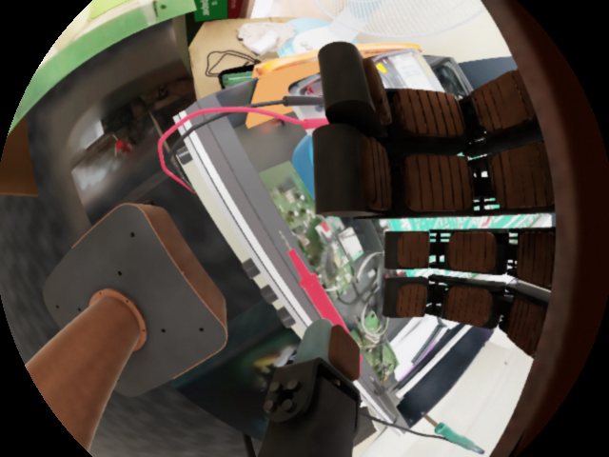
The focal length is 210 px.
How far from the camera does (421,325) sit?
26.6 cm

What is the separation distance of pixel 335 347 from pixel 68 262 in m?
0.70

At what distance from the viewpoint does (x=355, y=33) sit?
379 mm

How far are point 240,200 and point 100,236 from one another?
0.53 metres

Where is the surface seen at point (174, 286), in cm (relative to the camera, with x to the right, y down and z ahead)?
(-31.8, 14.1, 44.6)

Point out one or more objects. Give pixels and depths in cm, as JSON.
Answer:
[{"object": "red test probe", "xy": [318, 292], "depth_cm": 12.4}]

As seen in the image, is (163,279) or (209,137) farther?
(163,279)

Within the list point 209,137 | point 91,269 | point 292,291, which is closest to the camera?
point 209,137

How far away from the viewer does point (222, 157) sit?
114mm

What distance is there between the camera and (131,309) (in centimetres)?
39.3

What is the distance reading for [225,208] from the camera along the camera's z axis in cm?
11.9

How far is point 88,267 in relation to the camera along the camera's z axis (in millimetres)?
349

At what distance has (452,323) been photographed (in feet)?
0.64

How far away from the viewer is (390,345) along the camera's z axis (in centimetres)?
25.5

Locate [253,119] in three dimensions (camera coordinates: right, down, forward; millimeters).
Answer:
(-48, -102, 180)

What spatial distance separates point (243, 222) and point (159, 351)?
590mm

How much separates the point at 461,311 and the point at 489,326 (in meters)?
0.02
